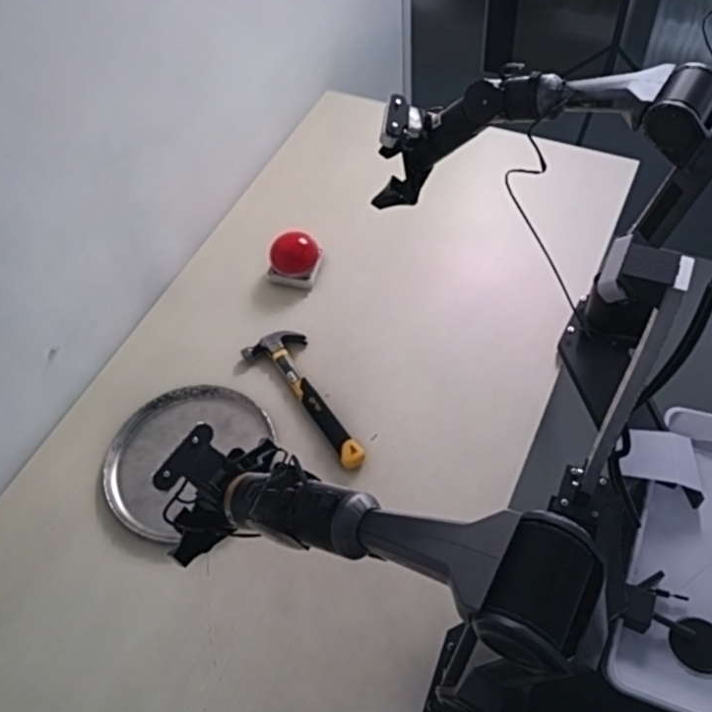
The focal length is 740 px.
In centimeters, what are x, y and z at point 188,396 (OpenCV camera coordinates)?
(-27.1, 6.4, 119.5)

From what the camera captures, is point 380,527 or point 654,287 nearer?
point 380,527

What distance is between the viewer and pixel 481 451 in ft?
3.64

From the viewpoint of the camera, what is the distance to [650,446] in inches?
42.13

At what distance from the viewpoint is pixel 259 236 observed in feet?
4.59

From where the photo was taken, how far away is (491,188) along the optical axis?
143.5 cm

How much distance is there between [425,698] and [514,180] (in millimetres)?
952

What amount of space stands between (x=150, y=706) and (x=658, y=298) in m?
0.77

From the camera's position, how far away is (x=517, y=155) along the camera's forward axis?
4.880 feet

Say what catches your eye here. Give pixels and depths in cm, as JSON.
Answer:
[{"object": "hammer", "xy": [274, 351], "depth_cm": 121.4}, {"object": "red button", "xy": [288, 267], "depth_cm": 127.8}]

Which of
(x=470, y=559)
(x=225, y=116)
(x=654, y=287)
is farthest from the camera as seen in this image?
(x=225, y=116)

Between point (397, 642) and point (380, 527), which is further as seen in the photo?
point (397, 642)

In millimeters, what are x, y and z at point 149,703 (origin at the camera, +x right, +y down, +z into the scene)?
(-257, 431, 942)

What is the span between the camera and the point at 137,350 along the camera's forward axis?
1261mm

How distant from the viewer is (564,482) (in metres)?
1.04

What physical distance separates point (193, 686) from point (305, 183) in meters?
0.94

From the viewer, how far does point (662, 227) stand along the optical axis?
96.8cm

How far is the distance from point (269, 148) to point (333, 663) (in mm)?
999
